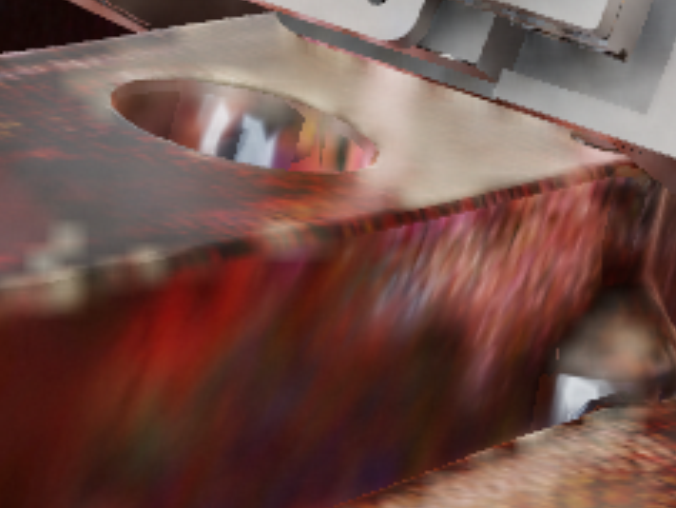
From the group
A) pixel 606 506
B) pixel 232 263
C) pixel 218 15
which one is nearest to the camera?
pixel 232 263

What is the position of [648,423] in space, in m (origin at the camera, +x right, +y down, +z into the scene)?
(0.034, 0.019, 0.320)

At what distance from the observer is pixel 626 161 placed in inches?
12.83

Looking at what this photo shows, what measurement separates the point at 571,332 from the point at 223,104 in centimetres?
4.6

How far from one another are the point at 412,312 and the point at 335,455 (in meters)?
0.017

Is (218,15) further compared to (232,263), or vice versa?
(218,15)

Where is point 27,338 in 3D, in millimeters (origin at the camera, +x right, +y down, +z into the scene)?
(-25, 7, 237)

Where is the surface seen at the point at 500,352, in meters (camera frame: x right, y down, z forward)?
(0.017, 0.011, 0.312)

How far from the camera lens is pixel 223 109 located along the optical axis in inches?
12.57

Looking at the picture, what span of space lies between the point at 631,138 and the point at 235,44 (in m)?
0.068

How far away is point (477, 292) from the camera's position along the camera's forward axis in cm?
30.3

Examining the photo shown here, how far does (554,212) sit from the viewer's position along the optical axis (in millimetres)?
313

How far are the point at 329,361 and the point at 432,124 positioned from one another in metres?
0.049

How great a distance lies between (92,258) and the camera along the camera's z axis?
0.812ft

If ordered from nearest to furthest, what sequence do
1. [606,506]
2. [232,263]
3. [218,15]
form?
[232,263]
[606,506]
[218,15]

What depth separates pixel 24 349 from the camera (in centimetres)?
23.7

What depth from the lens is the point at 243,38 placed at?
1.110 ft

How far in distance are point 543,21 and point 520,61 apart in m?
0.012

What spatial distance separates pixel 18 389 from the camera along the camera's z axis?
0.238 metres

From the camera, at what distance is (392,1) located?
282mm

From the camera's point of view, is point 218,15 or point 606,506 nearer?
point 606,506

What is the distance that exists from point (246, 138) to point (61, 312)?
0.084m
